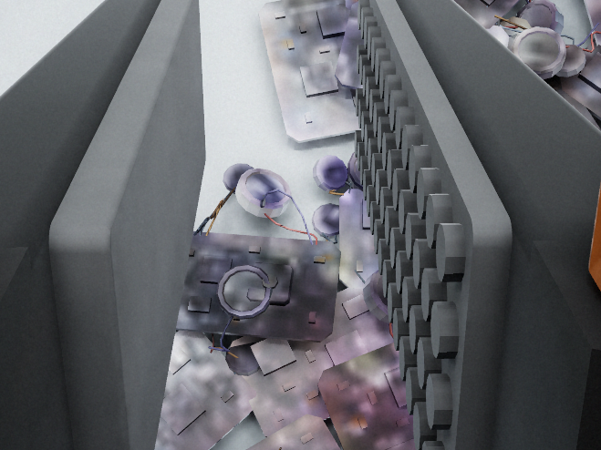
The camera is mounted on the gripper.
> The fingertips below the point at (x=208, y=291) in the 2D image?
No.
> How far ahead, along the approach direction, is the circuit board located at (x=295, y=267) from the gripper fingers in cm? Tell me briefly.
Approximately 2.0 cm.
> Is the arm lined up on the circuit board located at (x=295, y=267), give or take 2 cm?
no
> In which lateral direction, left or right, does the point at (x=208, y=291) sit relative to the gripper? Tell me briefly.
For the point at (x=208, y=291), it's left.
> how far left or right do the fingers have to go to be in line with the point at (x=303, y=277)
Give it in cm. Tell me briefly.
Roughly 0.3 cm right for the point at (x=303, y=277).
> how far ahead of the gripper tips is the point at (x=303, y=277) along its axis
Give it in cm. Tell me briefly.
That'd be 1.9 cm.
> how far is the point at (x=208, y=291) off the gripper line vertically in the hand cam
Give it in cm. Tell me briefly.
Approximately 3.6 cm down.
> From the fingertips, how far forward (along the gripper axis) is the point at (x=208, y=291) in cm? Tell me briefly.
Around 1.8 cm to go.
